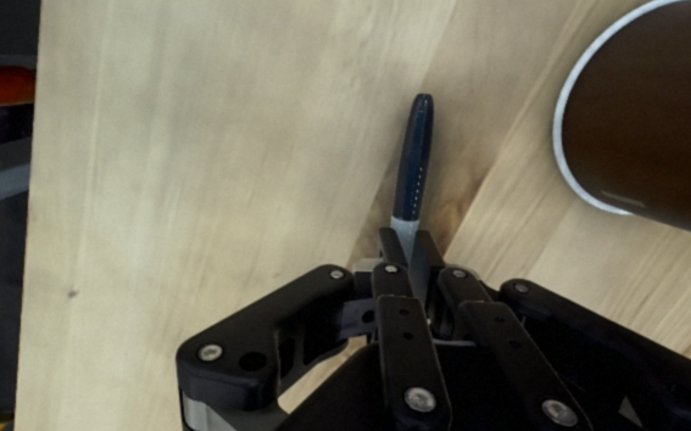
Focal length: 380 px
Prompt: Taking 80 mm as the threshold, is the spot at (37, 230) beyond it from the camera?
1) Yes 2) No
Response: 1) Yes

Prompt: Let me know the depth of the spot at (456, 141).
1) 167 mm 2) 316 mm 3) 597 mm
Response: 1) 167 mm

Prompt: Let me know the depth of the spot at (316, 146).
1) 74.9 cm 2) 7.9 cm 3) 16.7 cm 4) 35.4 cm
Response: 3) 16.7 cm

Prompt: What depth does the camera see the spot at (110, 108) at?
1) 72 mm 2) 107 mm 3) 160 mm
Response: 3) 160 mm

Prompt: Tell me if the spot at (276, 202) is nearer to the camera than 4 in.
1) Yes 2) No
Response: 2) No

